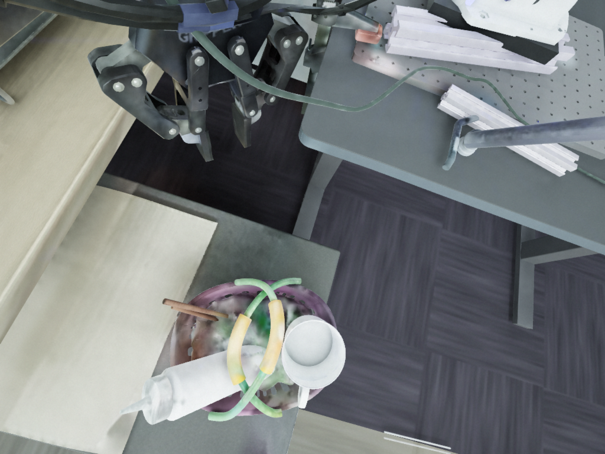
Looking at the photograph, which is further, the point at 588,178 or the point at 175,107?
the point at 588,178

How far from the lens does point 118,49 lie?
6.26 inches

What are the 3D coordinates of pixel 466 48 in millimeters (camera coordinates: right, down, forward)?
(258, -281, 453)

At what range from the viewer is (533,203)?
43.1 cm

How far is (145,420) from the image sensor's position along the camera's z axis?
0.409m

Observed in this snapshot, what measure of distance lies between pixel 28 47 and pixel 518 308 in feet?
4.928

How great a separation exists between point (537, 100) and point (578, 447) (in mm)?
1344

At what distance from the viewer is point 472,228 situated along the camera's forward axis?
1258 millimetres

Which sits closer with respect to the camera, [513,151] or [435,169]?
[435,169]

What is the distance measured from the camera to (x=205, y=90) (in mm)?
186

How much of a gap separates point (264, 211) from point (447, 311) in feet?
2.665

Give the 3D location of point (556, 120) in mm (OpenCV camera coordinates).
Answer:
(417, -175, 473)

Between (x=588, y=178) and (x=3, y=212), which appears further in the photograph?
(x=588, y=178)

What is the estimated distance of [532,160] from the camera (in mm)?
447

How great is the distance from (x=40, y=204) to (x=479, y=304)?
1.351m

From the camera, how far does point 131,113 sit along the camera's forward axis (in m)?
0.176

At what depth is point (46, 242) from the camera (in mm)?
271
